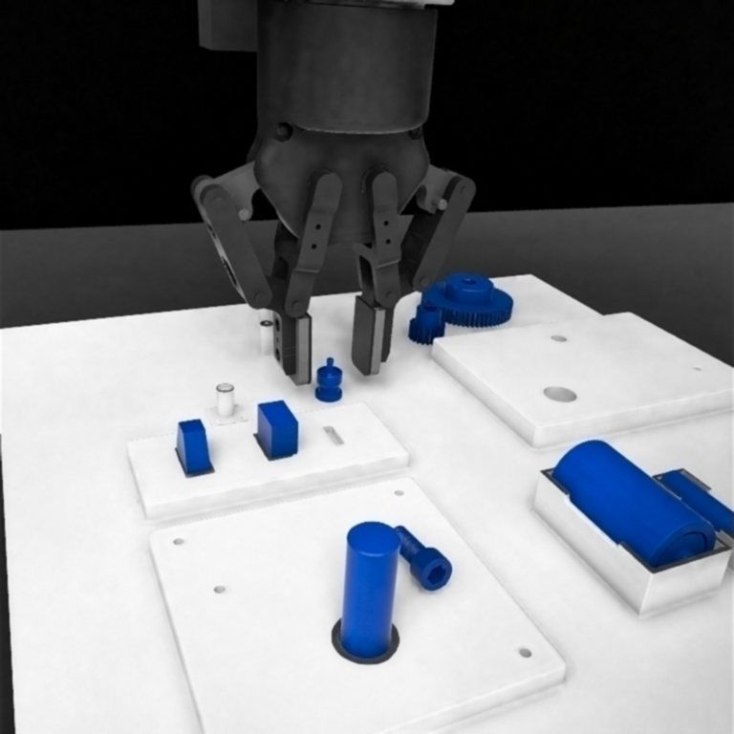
**Question:** Is the distance from the camera to the blue block located at x=187, y=450 greater than the distance to the small blue bolt located at x=434, y=577?
A: Yes
B: No
**Answer:** A

**Question:** Is the distance from the camera to the small blue gear located at x=424, y=333 greater than the distance to the small blue cylindrical connector located at x=330, y=378?
A: No
B: Yes
**Answer:** B

**Question:** Is the distance from the camera to the large blue cylinder located at x=595, y=475 greater than the distance to the blue peg located at x=364, y=549?
A: No
B: Yes
**Answer:** B

**Question:** Is the distance from the camera to pixel x=265, y=357 greater than the distance to pixel x=367, y=137?
A: No
B: Yes
**Answer:** B

**Question:** Is the distance from the camera to pixel x=377, y=520 greater than the distance to pixel x=246, y=348?
A: Yes
B: No
**Answer:** B

